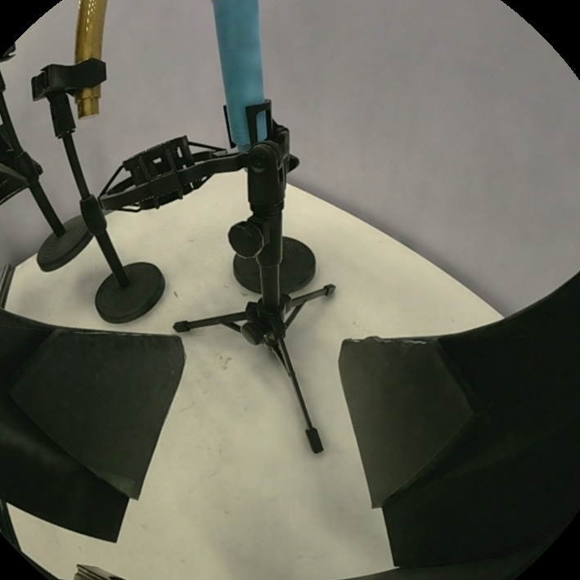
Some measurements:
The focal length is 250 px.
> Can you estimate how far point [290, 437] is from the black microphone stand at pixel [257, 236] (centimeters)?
Approximately 17.1 cm.
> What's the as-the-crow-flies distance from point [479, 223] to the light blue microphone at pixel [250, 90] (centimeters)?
Approximately 34.2 cm.
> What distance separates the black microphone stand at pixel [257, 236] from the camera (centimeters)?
Approximately 13.6 cm.
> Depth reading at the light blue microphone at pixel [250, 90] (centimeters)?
Approximately 15.2 cm.
